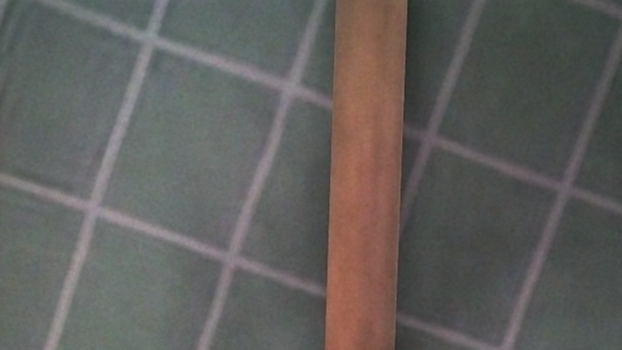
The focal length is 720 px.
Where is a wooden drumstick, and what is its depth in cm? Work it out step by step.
Location: (363, 48)
Edge pixels: (327, 278), (397, 281)
Span in pixels = √((397 - 327)² + (281 - 278)²) = 70 px
Real span ≈ 1.5 cm
Depth = focal length · real span / span in pixels = 720 · 1.5 / 70 = 15.4 cm
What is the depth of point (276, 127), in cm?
18.4
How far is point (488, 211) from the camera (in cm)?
18.7
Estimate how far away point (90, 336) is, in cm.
18.8
